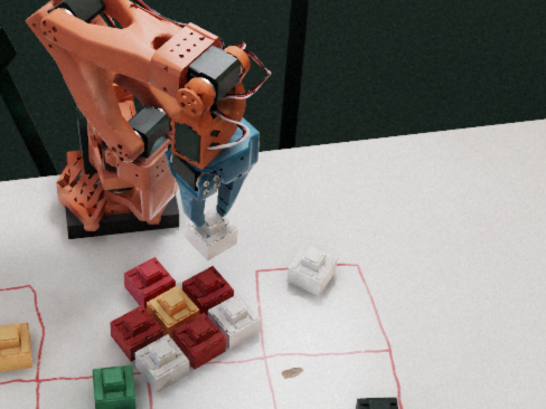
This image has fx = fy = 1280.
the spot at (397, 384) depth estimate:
1061 millimetres.
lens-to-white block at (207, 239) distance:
1073 millimetres.
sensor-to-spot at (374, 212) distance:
1185 millimetres.
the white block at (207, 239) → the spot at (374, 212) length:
187 millimetres.
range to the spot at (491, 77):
2430 millimetres.
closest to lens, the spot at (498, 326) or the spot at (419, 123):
The spot at (498, 326).
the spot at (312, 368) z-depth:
1068 millimetres.
